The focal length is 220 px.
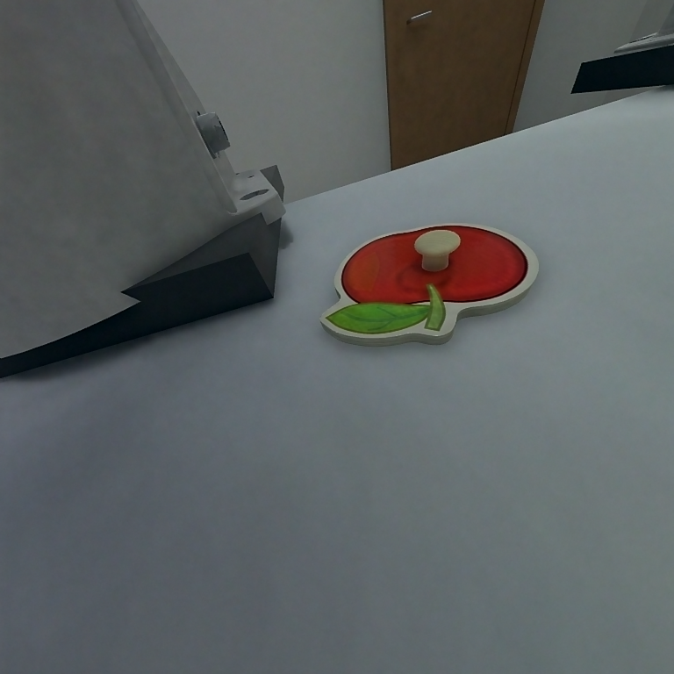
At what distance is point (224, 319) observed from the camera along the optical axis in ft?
0.295

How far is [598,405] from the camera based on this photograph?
40 millimetres

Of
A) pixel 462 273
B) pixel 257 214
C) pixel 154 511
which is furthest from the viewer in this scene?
pixel 257 214

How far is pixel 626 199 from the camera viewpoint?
81mm

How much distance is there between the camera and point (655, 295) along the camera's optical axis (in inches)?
2.07

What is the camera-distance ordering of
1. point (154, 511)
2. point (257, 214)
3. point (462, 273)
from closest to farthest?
point (154, 511)
point (462, 273)
point (257, 214)

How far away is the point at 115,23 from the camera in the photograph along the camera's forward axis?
64 mm

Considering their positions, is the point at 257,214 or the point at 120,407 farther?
the point at 257,214

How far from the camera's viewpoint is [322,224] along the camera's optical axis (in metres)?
0.137

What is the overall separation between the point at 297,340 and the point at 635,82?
330mm

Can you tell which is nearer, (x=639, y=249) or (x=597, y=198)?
(x=639, y=249)

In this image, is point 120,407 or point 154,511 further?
point 120,407

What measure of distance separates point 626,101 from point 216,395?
0.324 metres

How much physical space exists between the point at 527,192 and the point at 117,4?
0.159m

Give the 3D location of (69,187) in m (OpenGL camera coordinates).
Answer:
(-0.079, 0.044, -0.066)

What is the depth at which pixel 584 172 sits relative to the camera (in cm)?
10.2

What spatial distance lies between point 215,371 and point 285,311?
31 mm

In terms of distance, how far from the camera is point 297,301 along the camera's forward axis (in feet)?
0.282

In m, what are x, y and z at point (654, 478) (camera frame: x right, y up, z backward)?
(0.047, -0.021, -0.033)

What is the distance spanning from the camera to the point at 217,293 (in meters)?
0.083

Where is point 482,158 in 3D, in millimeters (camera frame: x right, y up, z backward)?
(99, 121, -151)

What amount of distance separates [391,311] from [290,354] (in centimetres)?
3.3

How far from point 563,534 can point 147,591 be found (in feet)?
0.216
